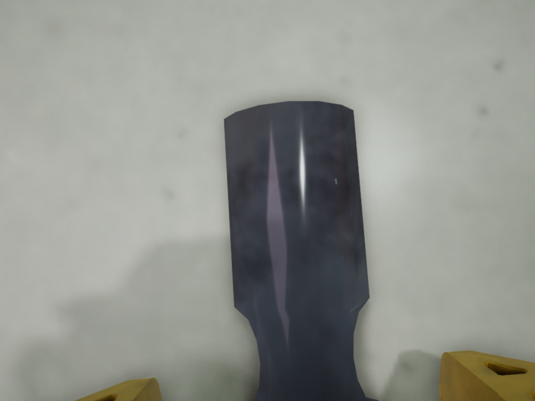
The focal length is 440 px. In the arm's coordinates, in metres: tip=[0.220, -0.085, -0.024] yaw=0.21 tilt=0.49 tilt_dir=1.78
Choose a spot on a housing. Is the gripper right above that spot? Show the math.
Housing: at (307, 362)
Where the gripper would land: (300, 380)
Error right in the image ≈ 0.002 m
Error up in the image ≈ 0.004 m
Image right, in the arm's axes = (cos(yaw), sin(yaw)) = (cos(0.21), sin(0.21)) = (0.978, 0.208)
Image up, in the arm's axes = (-sin(yaw), cos(yaw)) = (-0.208, 0.978)
Move = error right * image right + error up * image up = 0.002 * (0.978, 0.208) + 0.004 * (-0.208, 0.978) = (0.001, 0.004) m
Goal = tip + move = (0.220, -0.085) + (0.001, 0.004) = (0.221, -0.081) m
Length of the move = sqrt(0.001^2 + 0.004^2) = 0.004 m
Lined up (within 0.02 m)? 0.004 < 0.02, so yes
